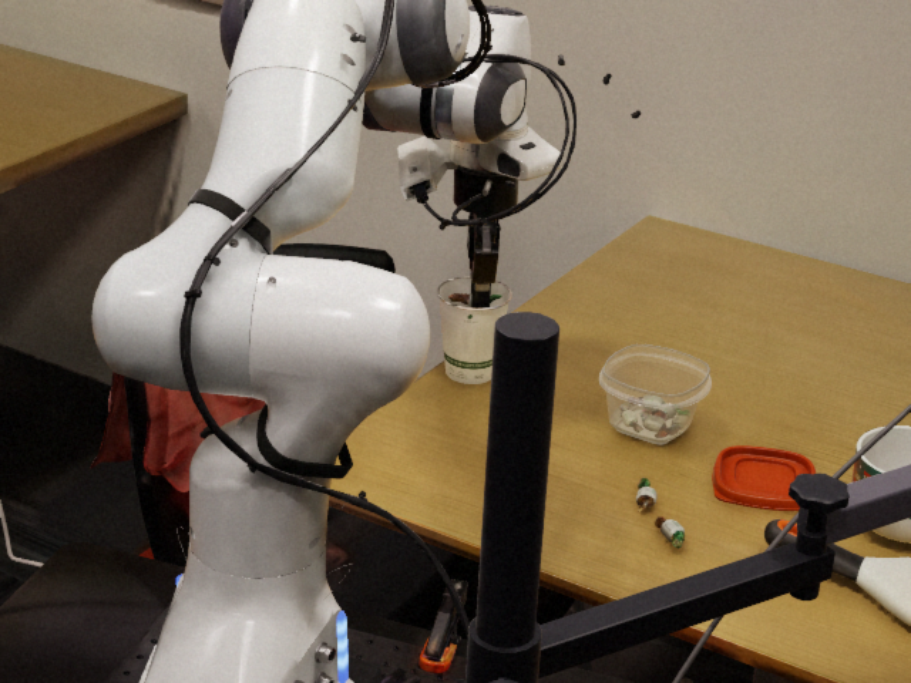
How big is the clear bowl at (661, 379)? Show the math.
Actual span: about 11.5 cm
Opposite edges: (599, 375), (695, 407)
Span in pixels = sqrt((695 - 599)^2 + (407 - 375)^2) = 101 px
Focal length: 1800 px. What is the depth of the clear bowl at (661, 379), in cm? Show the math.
Depth = focal length * actual span / span in pixels = 1800 * 11.5 / 101 = 205.0 cm
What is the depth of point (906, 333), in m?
2.333
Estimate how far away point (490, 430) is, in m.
0.891
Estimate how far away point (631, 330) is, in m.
2.305
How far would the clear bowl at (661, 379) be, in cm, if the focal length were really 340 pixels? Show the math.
Depth = focal length * actual span / span in pixels = 340 * 11.5 / 101 = 38.7 cm
